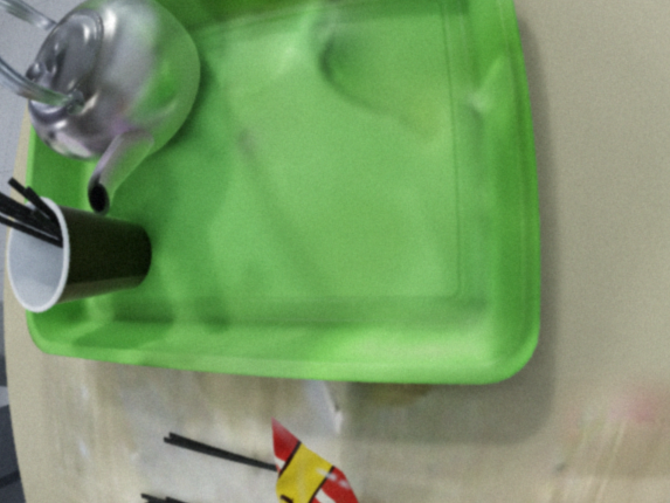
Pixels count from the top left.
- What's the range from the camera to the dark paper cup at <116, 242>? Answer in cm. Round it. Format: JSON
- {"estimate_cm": 25}
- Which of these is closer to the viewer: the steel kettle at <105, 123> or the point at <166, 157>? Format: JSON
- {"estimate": "steel kettle at <105, 123>"}
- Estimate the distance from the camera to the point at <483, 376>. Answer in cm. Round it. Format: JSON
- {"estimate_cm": 18}
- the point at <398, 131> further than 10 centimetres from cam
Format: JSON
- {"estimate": true}
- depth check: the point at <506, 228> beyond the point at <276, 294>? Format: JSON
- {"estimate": false}
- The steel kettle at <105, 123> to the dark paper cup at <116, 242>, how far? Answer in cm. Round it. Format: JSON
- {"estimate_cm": 8}
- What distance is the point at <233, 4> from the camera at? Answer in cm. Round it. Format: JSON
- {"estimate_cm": 27}
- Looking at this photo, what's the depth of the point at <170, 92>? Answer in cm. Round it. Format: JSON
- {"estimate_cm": 24}
